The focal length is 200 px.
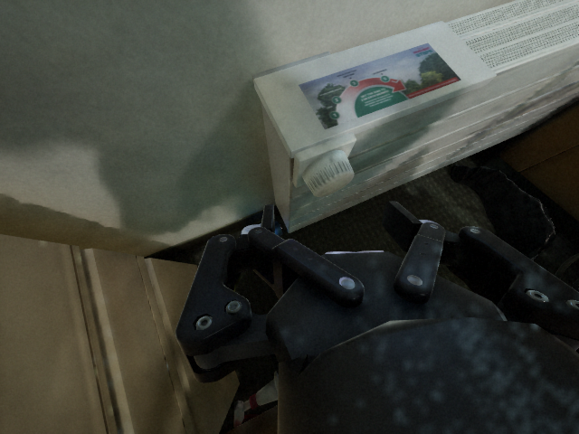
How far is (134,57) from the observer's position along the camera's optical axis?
0.663 feet

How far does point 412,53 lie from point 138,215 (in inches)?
22.85

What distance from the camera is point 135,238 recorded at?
1.765 feet

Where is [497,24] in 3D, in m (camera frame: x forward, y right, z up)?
(0.308, 0.317, 0.293)

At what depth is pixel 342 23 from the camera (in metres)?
0.257

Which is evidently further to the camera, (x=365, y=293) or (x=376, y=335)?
(x=365, y=293)

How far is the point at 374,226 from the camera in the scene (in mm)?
846

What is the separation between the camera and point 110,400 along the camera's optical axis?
0.245 m

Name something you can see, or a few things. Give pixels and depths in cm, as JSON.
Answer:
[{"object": "dark crumpled clothing", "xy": [532, 230], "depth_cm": 76.0}, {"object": "knob", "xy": [328, 172], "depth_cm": 24.2}]

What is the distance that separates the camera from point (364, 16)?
26.1cm

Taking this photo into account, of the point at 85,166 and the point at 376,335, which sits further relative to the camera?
the point at 85,166

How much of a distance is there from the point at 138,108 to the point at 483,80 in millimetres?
447

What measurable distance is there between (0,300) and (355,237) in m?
0.841

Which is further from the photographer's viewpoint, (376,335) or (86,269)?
(86,269)

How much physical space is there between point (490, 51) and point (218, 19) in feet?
1.220

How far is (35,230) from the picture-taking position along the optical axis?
0.360 meters

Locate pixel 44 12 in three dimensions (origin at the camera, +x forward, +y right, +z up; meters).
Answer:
(0.156, -0.189, 0.158)

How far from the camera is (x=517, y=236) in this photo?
0.782m
